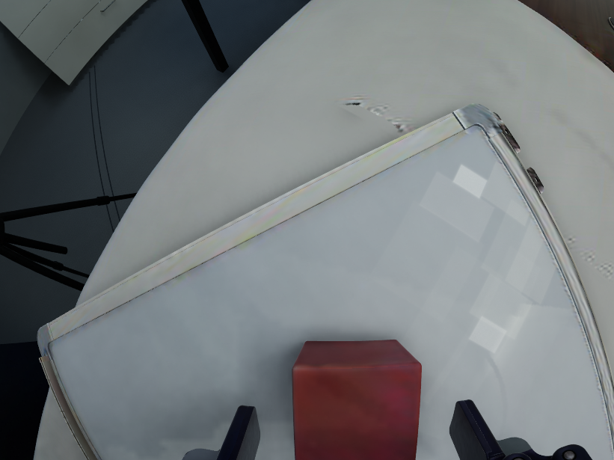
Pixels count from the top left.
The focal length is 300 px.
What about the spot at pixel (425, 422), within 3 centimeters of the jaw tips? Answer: no
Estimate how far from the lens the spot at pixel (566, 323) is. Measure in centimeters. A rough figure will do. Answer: The camera is 14 centimeters from the spot at pixel (566, 323).
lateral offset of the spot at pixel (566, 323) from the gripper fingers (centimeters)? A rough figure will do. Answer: Best guess: 15 centimeters to the right.
